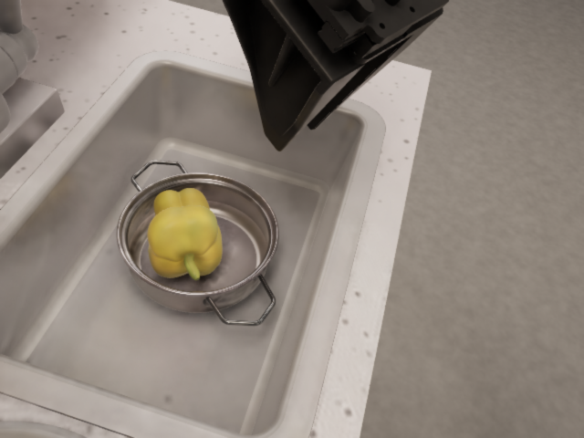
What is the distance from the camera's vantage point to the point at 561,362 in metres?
0.991

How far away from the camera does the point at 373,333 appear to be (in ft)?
0.881

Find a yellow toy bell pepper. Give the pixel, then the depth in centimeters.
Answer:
[176,239], 32.1 centimeters

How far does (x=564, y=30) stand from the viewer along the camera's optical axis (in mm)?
1863

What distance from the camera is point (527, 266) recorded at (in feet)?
3.720

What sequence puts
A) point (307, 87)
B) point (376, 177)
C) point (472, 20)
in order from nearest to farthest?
point (307, 87) < point (376, 177) < point (472, 20)

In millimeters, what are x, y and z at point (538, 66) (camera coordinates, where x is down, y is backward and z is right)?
(-471, -1683, 761)

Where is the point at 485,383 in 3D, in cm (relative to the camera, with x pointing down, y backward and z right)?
(28.5, -94.4, 33.5)

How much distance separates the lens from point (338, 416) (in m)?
0.239

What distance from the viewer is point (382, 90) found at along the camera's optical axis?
0.407m

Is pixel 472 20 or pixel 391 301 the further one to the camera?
pixel 472 20

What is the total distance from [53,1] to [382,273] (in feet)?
1.114

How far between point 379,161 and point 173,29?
0.653ft

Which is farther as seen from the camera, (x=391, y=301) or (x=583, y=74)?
(x=583, y=74)

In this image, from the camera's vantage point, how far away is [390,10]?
19.4 cm

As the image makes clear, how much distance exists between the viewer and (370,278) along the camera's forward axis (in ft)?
0.953

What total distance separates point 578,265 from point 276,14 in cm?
114.9

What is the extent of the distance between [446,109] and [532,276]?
54.9 cm
